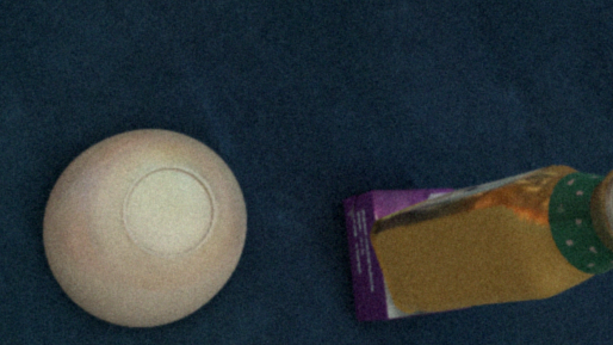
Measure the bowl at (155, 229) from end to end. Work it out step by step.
Real span ≈ 10.9 cm
Opposite edges: (53, 273), (237, 182)
Apparent span = √((237 − 53)² + (273 − 182)²) = 205 px
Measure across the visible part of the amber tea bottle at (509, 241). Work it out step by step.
Real span ≈ 6.1 cm
Opposite edges: (494, 181), (525, 300)
Apparent span = √((525 − 494)² + (300 − 181)²) = 123 px
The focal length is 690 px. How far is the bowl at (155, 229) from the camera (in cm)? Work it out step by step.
Distance from the camera = focal length × real span / apparent span = 690 × 10.9 / 205 = 36.7 cm
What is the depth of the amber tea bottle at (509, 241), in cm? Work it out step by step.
Distance from the camera = focal length × real span / apparent span = 690 × 6.1 / 123 = 34.2 cm
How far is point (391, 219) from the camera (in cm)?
41.1
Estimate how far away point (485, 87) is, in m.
0.56
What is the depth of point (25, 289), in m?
0.37
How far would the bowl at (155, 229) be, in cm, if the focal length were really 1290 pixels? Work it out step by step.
Distance from the camera = focal length × real span / apparent span = 1290 × 10.9 / 205 = 68.6 cm
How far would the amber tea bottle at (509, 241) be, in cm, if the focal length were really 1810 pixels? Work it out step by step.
Distance from the camera = focal length × real span / apparent span = 1810 × 6.1 / 123 = 89.8 cm
